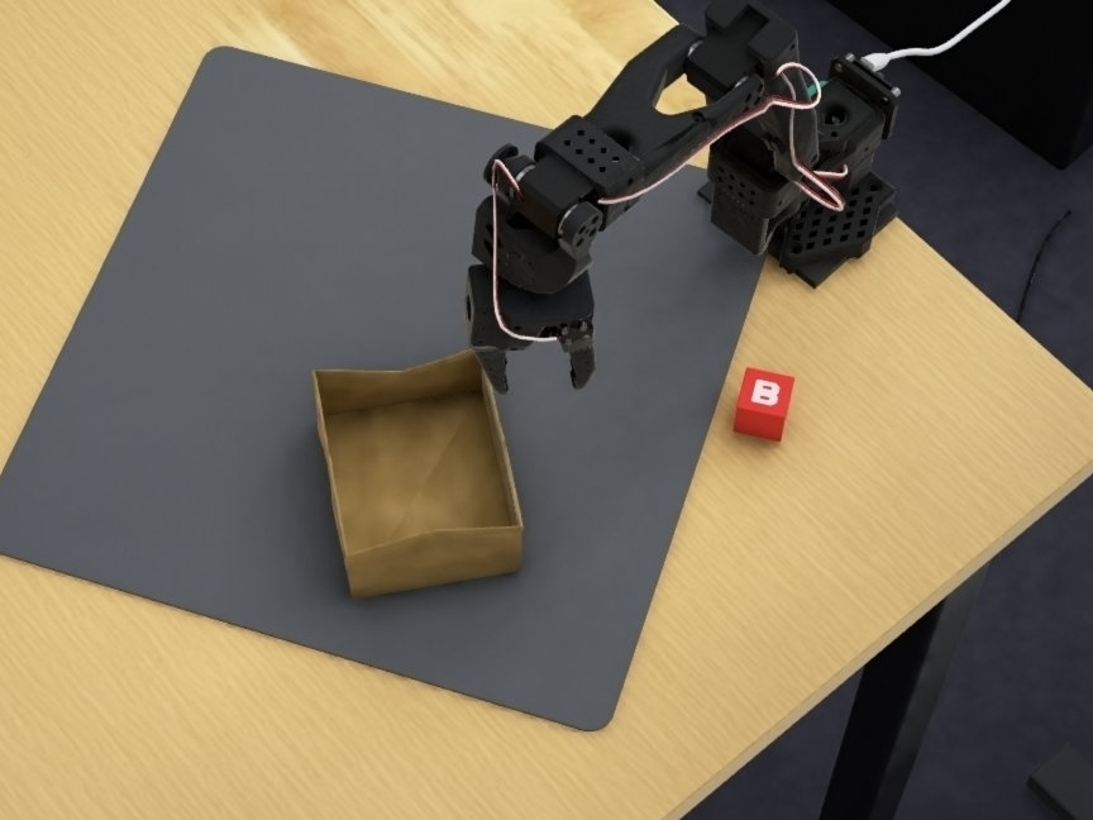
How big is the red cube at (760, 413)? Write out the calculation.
Real size ≈ 4.0 cm
Endpoints: (756, 436), (770, 372)
Size in pixels = √((770 - 756)² + (436 - 372)²) = 66 px
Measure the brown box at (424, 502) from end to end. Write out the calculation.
Real size ≈ 13.0 cm
Endpoints: (401, 370), (439, 584)
Size in pixels = √((439 - 401)² + (584 - 370)²) = 217 px
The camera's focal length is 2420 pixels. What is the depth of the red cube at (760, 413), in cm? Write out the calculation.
Depth = focal length × real size / size in pixels = 2420 × 4.0 / 66 = 146.7 cm
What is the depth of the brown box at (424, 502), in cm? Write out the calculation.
Depth = focal length × real size / size in pixels = 2420 × 13.0 / 217 = 145.0 cm
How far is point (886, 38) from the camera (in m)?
2.515
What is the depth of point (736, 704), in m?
1.371
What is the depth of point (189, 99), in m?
1.584
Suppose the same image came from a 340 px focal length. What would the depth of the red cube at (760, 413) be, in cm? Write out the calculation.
Depth = focal length × real size / size in pixels = 340 × 4.0 / 66 = 20.6 cm
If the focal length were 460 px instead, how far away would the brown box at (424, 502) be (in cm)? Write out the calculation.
Depth = focal length × real size / size in pixels = 460 × 13.0 / 217 = 27.6 cm
